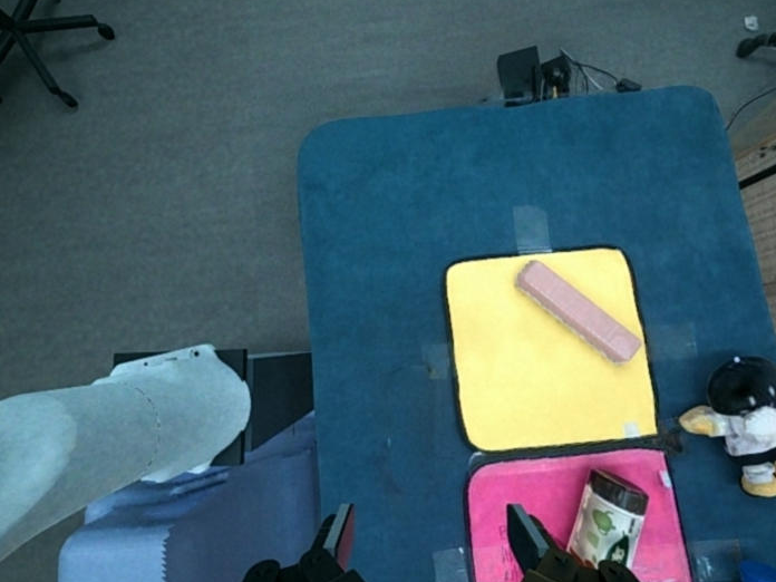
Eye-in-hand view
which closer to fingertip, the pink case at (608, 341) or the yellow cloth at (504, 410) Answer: The yellow cloth.
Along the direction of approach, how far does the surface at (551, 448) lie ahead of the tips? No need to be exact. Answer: 0.27 metres.
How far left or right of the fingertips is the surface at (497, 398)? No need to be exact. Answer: 0.12 metres to the right.
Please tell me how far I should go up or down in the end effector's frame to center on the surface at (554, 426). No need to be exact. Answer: 0.03 metres down.
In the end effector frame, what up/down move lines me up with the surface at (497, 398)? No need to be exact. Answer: 0.01 metres up.
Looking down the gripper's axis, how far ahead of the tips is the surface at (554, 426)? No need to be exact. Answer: 0.27 metres.
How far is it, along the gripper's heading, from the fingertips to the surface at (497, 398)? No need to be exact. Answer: 0.27 metres.
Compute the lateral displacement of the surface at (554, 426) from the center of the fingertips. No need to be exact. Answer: 0.20 metres to the right.
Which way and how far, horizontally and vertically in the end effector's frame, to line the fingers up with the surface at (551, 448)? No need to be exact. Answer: 0.19 metres to the right, 0.06 metres down.
